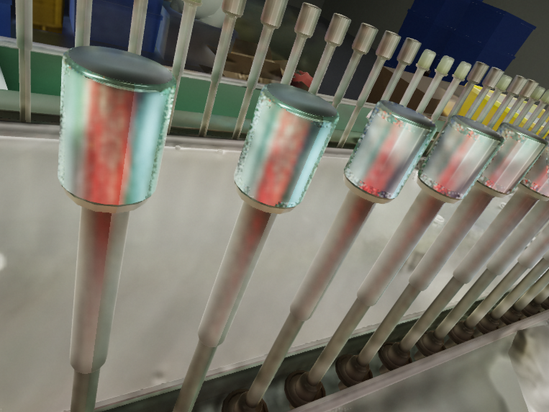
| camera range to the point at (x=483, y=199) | 22.4 centimeters |
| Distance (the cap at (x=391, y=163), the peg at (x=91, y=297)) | 11.7 centimeters |
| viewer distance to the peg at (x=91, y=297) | 12.4 centimeters |
